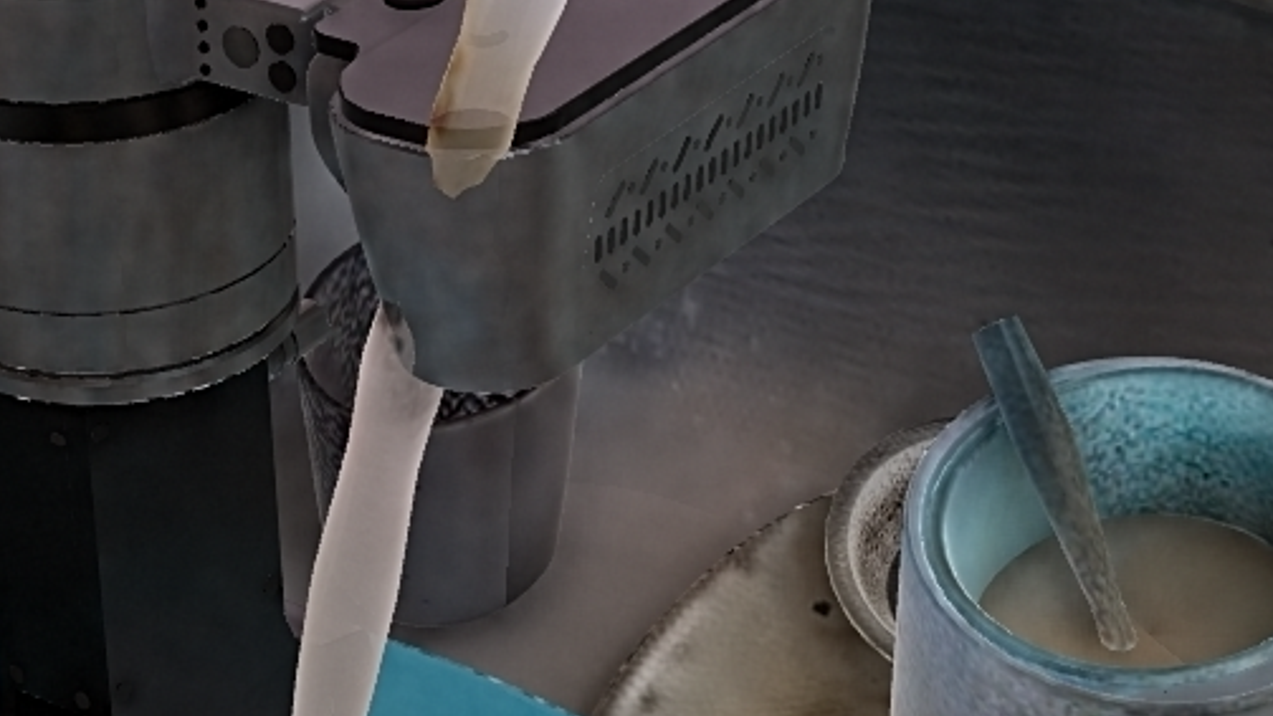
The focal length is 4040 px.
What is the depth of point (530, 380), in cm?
52.0
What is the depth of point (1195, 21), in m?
0.76
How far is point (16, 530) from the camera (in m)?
0.61
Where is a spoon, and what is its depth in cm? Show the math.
Location: (1003, 350)
Edges: (996, 321), (1128, 649)
Span in pixels = √((1128 − 996)² + (649 − 321)²) = 354 px
Real span ≈ 6.1 cm
Distance from the camera = focal length × real span ÷ span in pixels = 4040 × 6.1 ÷ 354 = 69.6 cm
